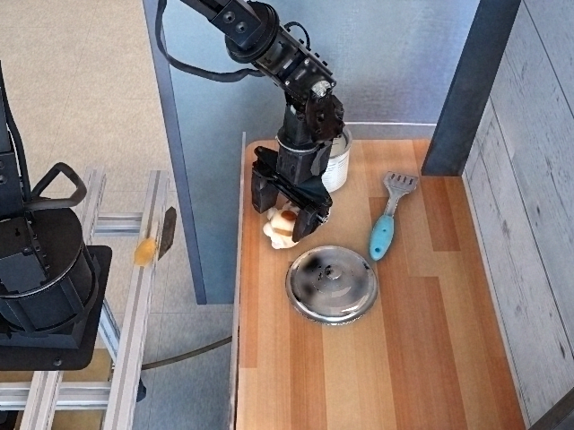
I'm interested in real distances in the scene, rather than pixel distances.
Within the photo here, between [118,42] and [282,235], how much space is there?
127.5cm

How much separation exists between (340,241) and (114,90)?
1116mm

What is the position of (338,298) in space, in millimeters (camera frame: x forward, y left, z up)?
(586, -49, -79)

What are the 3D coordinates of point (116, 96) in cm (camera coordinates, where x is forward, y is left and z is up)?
(156.6, 43.0, 29.9)

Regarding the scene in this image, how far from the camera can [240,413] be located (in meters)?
0.529

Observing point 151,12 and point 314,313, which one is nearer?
point 314,313

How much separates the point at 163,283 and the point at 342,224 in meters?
0.655

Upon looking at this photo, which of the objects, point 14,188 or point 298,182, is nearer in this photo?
point 14,188

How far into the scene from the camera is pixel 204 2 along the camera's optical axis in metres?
0.416

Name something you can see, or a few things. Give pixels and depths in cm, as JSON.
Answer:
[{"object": "silver pot lid", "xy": [330, 278], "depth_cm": 58.8}, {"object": "slotted spatula", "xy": [384, 224], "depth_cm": 63.8}]

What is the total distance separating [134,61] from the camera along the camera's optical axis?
165.3cm

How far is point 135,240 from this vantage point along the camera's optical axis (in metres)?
1.288

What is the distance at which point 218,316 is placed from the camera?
1.179 m

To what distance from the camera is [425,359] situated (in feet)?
1.840

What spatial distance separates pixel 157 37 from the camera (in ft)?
1.417

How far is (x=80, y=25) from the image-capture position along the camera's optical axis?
1751 millimetres

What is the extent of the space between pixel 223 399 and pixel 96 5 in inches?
49.80

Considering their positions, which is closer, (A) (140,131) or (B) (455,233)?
(B) (455,233)
